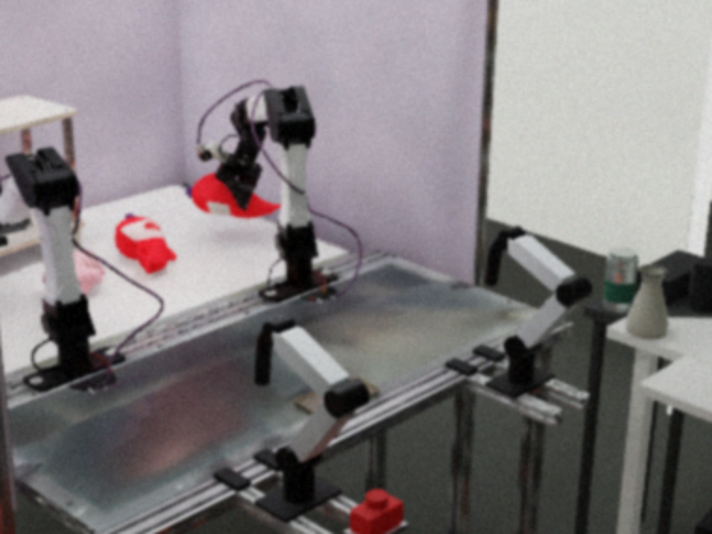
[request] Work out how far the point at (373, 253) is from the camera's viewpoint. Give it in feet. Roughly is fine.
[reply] 11ft
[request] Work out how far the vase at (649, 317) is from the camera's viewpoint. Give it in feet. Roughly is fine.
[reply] 9ft
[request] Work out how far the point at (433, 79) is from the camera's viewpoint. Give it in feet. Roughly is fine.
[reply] 10ft
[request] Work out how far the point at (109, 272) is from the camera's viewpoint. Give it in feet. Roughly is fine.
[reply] 10ft
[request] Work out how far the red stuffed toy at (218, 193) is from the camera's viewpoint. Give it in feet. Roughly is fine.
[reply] 10ft
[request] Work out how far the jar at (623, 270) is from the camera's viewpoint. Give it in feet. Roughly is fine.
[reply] 9ft
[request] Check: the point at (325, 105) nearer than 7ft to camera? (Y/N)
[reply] N
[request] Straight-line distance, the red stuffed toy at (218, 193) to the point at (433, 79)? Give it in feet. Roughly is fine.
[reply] 2ft
